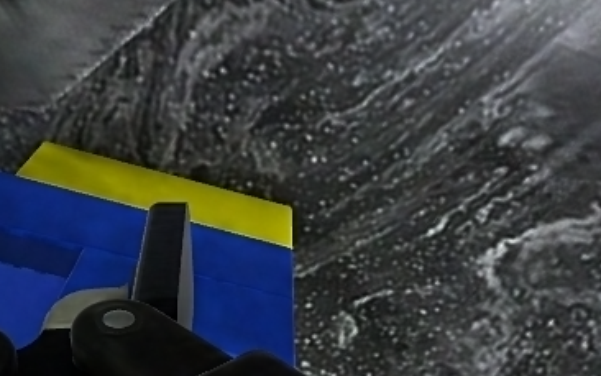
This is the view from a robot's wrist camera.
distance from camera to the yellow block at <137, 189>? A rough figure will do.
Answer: 30 cm.
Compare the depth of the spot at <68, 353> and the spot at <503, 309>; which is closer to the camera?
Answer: The spot at <68, 353>.
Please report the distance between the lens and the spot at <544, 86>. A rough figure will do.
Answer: 32 cm.
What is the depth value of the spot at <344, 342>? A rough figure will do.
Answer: 35 cm.
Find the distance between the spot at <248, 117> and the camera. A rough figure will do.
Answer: 32 cm.
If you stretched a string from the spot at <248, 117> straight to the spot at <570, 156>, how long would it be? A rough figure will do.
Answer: 12 cm.
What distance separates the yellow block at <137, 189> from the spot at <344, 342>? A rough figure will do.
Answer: 11 cm.
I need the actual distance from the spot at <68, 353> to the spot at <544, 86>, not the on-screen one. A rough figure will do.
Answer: 24 cm.
